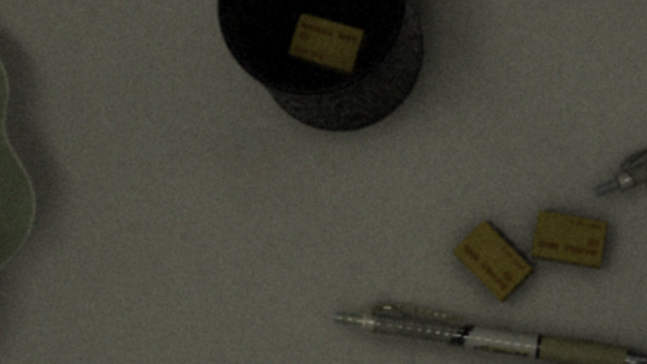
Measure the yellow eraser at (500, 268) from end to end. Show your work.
True size ≈ 3.3 cm
Opposite edges: (467, 235), (518, 286)
Size in the image = √((518 - 467)² + (286 - 235)²) = 72 px
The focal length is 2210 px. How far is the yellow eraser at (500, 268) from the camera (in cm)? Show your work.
Depth = focal length × true size / size in the image = 2210 × 3.3 / 72 = 101.3 cm
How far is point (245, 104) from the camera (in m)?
1.063
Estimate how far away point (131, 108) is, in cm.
106.8
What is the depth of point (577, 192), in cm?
103.5
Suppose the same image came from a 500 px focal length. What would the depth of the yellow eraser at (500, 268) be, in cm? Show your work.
Depth = focal length × true size / size in the image = 500 × 3.3 / 72 = 22.9 cm
